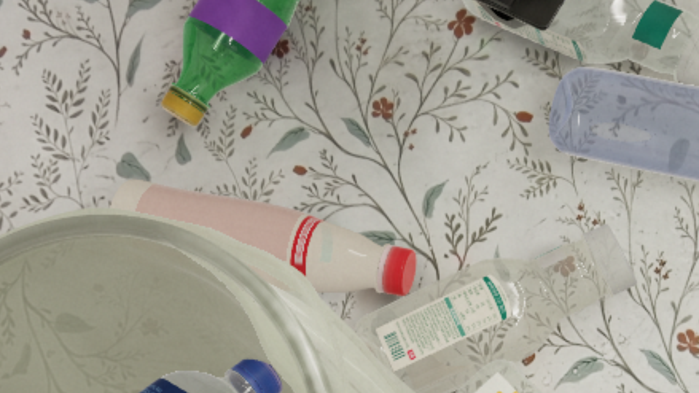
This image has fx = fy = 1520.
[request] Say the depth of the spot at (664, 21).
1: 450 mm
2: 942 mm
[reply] 2
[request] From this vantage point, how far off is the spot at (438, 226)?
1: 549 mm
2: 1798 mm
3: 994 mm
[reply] 3
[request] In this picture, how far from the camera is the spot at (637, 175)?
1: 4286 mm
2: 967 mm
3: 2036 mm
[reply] 2
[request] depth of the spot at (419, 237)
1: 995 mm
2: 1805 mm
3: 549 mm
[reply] 1
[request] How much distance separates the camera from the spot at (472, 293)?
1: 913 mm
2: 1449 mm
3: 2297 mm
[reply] 1
